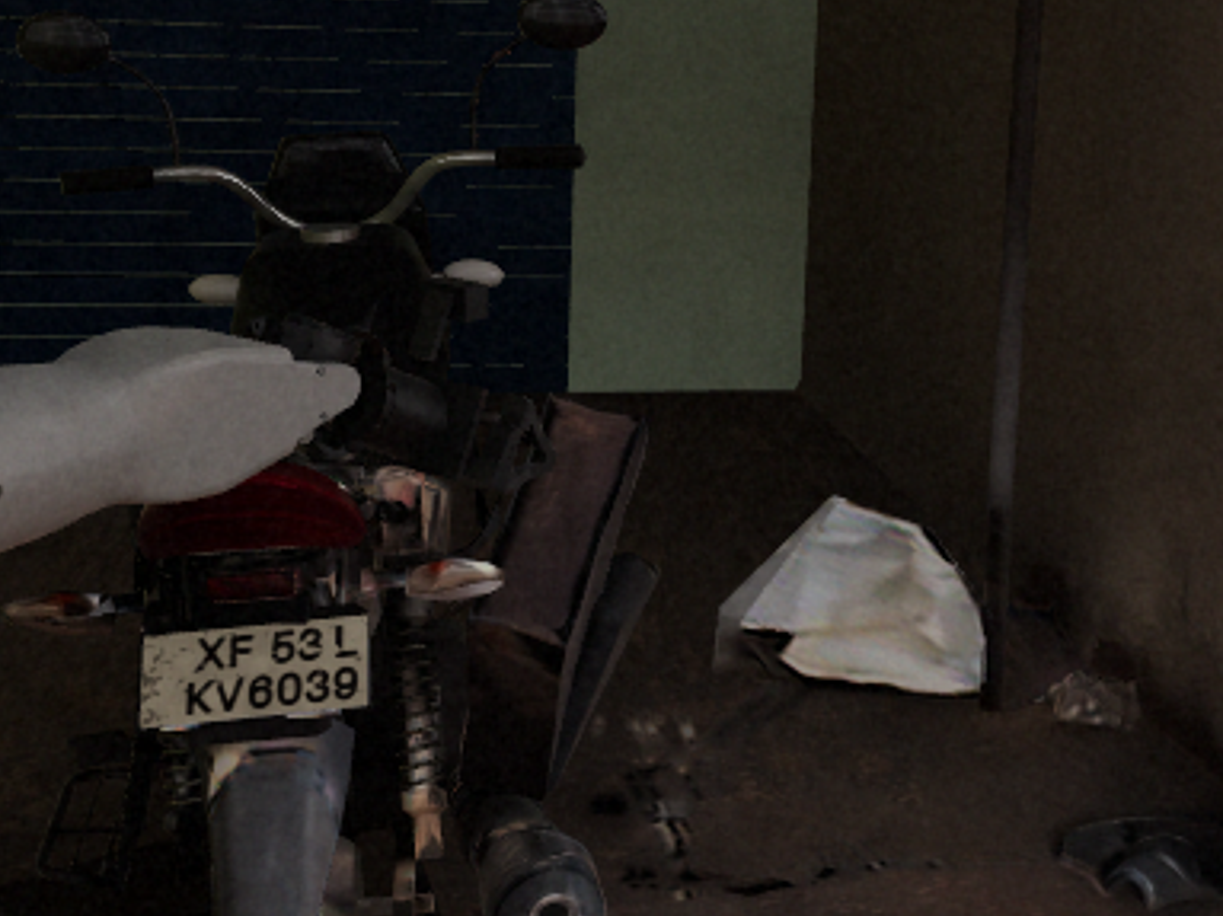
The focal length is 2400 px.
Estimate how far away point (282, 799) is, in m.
2.182
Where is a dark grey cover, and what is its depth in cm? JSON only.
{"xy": [1112, 847], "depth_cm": 349.1}
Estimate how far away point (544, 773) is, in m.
2.569
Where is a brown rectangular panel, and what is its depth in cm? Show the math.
Pixel: (518, 630)
Endpoints: (493, 791), (628, 415)
Size in pixels = sqrt((628 - 493)**2 + (791 - 415)**2) = 400 px
Physical size ~ 43.3 cm
Distance from the camera = focal length * physical size / size in pixels = 2400 * 43.3 / 400 = 259.8 cm
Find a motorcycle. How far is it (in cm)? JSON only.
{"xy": [343, 700], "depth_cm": 220.2}
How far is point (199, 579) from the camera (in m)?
2.231
